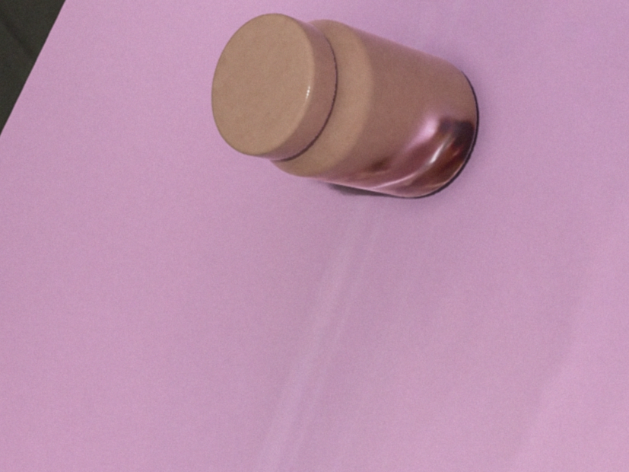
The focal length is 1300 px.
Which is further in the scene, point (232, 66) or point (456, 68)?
point (456, 68)

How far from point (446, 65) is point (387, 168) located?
5.4 centimetres

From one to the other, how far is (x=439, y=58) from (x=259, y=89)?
0.090 m

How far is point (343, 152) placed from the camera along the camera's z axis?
1.562 feet

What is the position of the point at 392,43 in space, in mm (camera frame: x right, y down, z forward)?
(30, -74, 501)

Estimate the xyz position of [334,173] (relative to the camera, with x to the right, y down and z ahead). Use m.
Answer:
(0.007, -0.023, 0.488)

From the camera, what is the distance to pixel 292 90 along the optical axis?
1.509 feet

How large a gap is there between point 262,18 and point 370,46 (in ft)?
0.134

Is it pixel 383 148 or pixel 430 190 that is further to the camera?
pixel 430 190

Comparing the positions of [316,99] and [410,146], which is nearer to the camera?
[316,99]

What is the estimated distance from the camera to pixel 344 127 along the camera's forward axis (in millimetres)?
471

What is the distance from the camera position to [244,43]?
0.480 m

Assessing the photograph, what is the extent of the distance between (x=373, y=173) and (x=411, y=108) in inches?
1.12

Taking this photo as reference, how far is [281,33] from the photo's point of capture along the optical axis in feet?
1.532

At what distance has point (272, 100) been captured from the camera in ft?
1.530

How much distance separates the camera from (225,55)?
486 millimetres

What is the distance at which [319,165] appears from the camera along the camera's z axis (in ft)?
1.577
